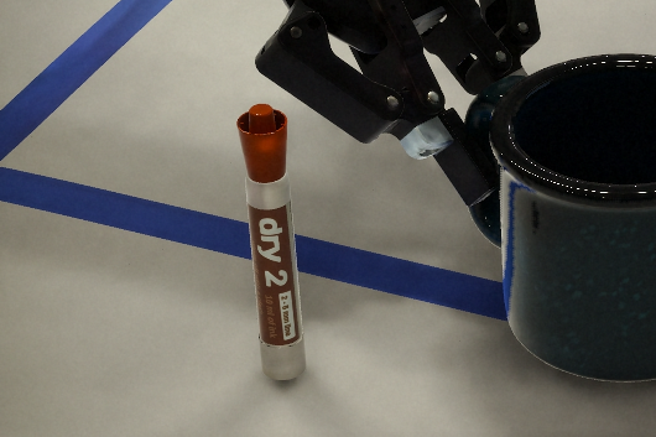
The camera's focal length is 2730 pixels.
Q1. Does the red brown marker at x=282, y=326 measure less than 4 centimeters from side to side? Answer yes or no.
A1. Yes

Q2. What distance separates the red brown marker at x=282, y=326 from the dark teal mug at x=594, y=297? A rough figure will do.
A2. 12 centimeters

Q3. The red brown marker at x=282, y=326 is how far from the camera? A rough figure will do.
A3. 106 centimeters

